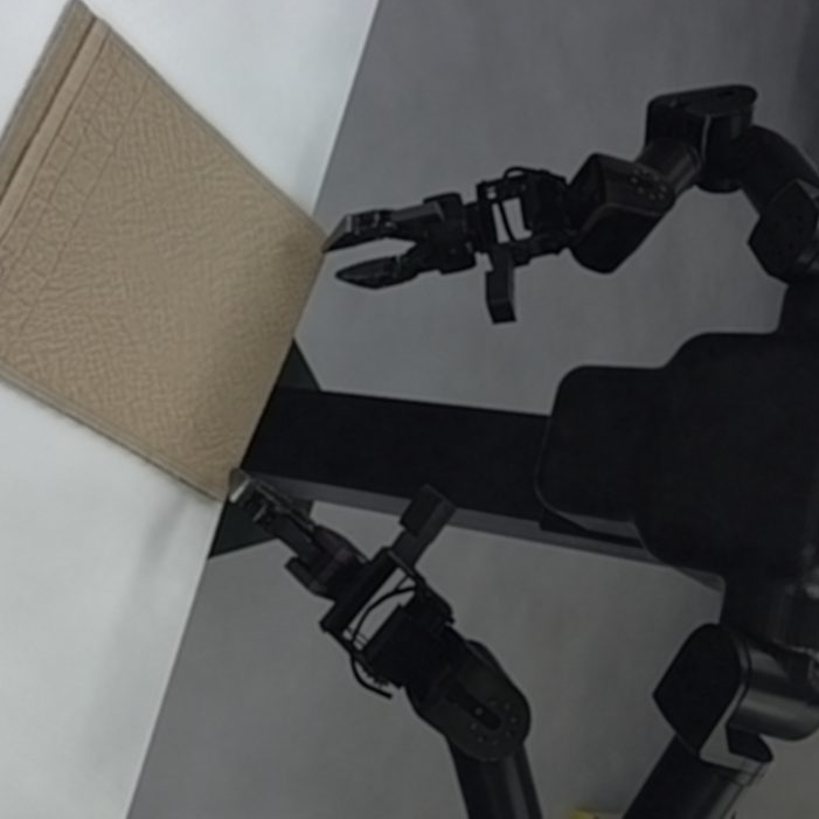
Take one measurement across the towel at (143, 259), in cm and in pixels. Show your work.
Physical span ≈ 33.4 cm
Opposite edges: (63, 414), (212, 126)
Apparent span = √((212 − 63)² + (414 − 126)²) = 324 px
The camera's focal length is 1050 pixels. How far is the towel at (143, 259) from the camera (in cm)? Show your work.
Distance = focal length × physical span ÷ apparent span = 1050 × 33.4 ÷ 324 = 108.2 cm
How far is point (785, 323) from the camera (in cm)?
109.6
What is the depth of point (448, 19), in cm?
276.1
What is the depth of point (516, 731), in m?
0.969
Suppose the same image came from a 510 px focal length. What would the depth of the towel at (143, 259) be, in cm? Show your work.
Distance = focal length × physical span ÷ apparent span = 510 × 33.4 ÷ 324 = 52.6 cm
